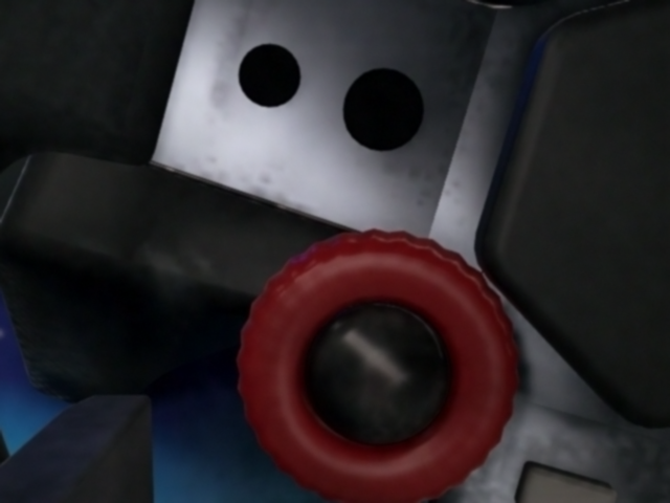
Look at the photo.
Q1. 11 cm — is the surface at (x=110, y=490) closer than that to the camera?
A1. Yes

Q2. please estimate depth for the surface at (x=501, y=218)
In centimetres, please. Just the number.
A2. 10.3

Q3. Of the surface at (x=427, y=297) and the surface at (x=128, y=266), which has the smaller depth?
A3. surface at (x=427, y=297)

